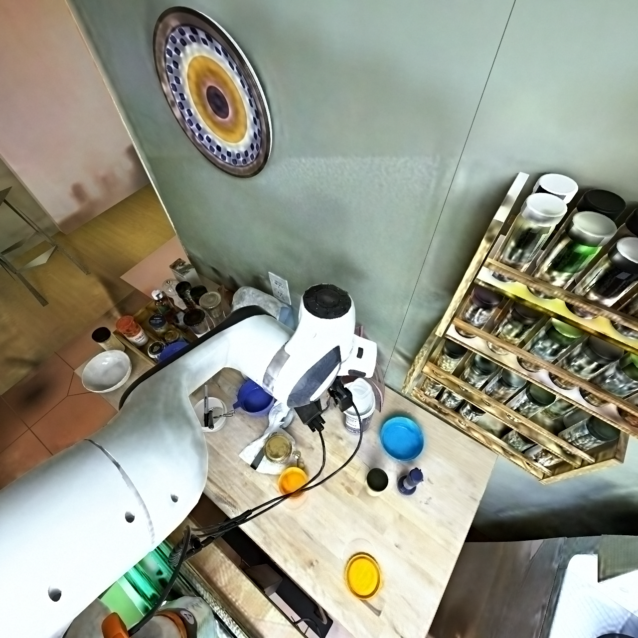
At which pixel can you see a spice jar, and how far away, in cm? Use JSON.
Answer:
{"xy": [510, 336], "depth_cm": 48.0}

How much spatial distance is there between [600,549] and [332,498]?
1.875 ft

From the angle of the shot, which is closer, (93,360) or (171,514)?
(171,514)

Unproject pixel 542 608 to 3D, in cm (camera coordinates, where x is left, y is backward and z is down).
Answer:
(-50.8, -76.0, 66.0)

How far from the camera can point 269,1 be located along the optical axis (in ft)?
1.448

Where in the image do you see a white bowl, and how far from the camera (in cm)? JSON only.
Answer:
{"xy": [103, 371], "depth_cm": 106.9}

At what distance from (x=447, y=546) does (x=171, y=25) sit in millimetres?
1168

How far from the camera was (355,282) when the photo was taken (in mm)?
765

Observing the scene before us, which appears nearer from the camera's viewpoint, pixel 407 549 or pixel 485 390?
pixel 485 390

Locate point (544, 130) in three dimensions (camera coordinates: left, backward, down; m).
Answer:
(-0.249, -0.369, -0.209)

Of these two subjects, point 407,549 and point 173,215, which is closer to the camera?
point 407,549

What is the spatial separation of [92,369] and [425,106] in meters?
1.139

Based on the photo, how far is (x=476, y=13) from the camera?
0.335m

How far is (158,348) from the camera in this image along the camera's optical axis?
1.013 metres

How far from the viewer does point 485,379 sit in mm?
593

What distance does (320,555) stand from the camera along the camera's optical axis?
0.787 meters

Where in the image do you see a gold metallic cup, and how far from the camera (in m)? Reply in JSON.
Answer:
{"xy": [272, 449], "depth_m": 0.857}

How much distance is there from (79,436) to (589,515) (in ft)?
7.491

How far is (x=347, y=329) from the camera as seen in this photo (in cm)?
47.8

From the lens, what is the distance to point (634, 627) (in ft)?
2.295
